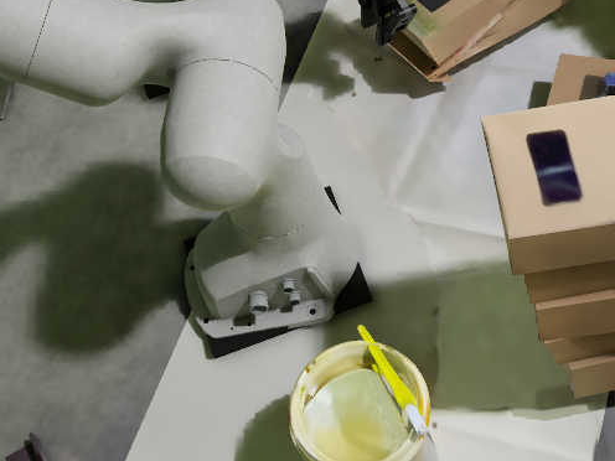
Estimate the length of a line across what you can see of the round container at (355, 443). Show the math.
Physical span ≈ 15.3 cm
Opposite edges: (302, 371), (423, 458)
Apparent span = √((423 − 302)² + (458 − 371)²) = 149 px
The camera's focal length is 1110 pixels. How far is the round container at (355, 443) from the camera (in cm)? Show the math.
Distance = focal length × physical span / apparent span = 1110 × 15.3 / 149 = 114.0 cm
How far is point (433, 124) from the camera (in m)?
1.441
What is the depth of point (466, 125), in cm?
142.4
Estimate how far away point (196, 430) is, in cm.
128.7
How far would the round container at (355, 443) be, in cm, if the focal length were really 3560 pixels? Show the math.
Distance = focal length × physical span / apparent span = 3560 × 15.3 / 149 = 365.6 cm
